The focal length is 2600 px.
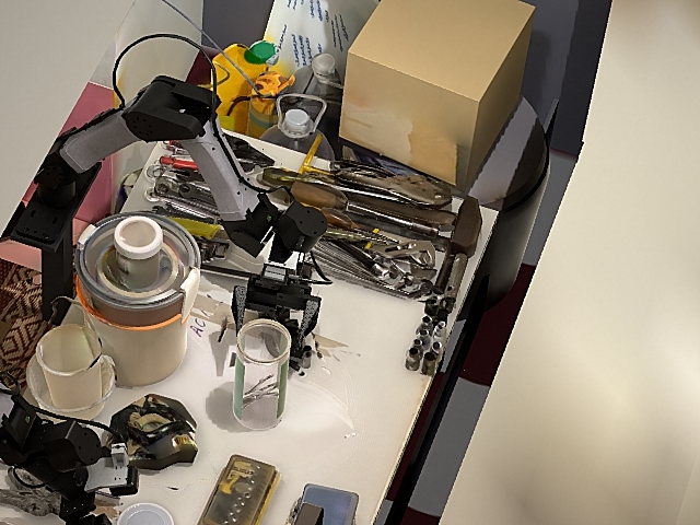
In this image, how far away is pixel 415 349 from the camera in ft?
13.947

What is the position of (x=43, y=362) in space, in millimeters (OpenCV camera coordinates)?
(-479, 156, 4068)

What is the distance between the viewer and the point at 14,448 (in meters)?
3.832

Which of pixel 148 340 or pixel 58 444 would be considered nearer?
pixel 58 444

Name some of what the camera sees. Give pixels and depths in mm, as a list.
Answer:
- cardboard box (455, 73): 4349 mm
- large cream cylinder (161, 330): 4090 mm
- clear plastic jar (255, 384): 4072 mm

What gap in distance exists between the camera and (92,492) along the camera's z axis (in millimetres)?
3911

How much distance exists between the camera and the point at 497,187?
455.1cm

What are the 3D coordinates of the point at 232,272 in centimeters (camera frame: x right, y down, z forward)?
(-19.7, 1.7, 435.5)

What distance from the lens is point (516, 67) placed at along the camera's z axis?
4510 millimetres

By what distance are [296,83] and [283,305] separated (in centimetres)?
67.0

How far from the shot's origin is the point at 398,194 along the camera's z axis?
4.455m

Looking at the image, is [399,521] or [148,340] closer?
[148,340]

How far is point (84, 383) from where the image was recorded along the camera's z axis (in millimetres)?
4081

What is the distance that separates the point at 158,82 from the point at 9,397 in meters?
0.608

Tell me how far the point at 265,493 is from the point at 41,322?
78.3 cm

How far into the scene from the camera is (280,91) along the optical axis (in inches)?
185.70

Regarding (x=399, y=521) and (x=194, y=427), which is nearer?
(x=194, y=427)

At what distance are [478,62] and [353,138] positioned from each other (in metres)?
0.280
